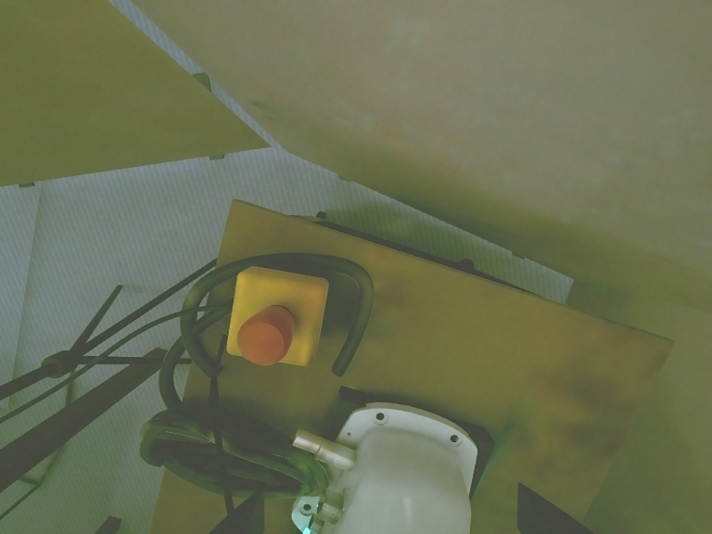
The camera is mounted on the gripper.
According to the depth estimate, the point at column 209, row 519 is 35.8 centimeters from the camera.
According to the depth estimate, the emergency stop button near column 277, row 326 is 20.7 centimeters from the camera.
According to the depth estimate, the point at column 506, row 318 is 31.8 centimeters from the camera.
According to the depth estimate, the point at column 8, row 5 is 25.0 centimeters from the camera.
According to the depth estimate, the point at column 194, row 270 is 89.5 centimeters from the camera.
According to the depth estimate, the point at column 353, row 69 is 20.6 centimeters from the camera.
